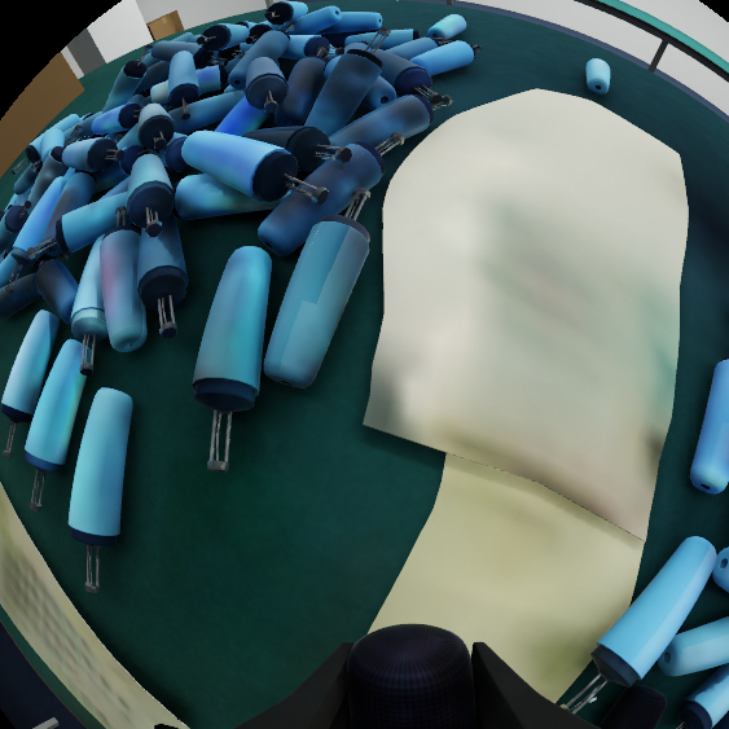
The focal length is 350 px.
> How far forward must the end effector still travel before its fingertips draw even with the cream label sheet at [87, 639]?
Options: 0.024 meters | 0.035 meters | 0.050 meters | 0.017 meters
0.035 meters
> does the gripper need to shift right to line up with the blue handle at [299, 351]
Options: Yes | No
No
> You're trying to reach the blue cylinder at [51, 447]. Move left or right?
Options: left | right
left
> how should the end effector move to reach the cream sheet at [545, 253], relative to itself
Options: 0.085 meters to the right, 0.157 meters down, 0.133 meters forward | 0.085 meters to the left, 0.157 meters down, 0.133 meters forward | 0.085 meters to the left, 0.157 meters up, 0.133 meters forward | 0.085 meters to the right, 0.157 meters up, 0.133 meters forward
0.085 meters to the right, 0.157 meters up, 0.133 meters forward
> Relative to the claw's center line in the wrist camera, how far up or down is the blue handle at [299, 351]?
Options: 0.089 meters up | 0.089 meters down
0.089 meters up
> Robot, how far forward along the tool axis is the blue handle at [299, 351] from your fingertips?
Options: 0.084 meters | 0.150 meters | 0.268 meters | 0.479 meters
0.084 meters
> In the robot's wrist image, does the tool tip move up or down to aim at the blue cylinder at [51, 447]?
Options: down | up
up
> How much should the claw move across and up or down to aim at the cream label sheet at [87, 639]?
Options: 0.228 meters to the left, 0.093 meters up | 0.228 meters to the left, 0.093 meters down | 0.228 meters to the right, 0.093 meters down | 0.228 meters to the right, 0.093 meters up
0.228 meters to the left, 0.093 meters down
